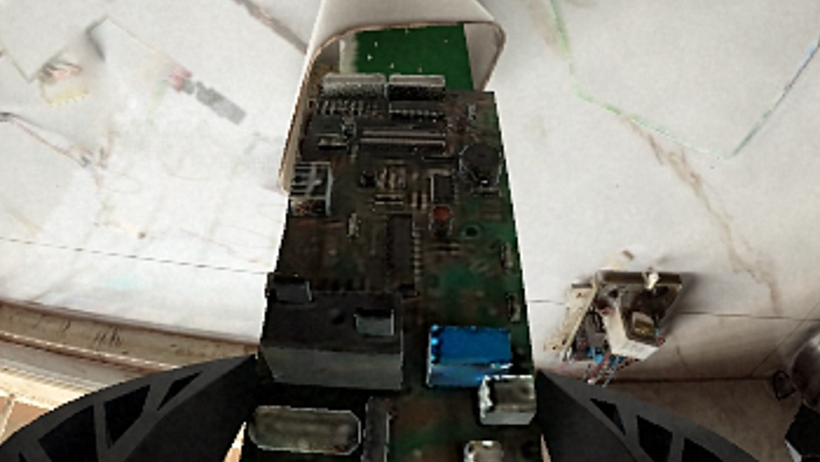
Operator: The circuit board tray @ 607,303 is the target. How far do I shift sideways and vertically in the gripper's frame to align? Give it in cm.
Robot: right 17.6 cm, then down 9.6 cm
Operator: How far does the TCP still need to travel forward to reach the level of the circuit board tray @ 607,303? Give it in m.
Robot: 0.302 m
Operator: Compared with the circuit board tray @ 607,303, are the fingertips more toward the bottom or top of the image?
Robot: bottom
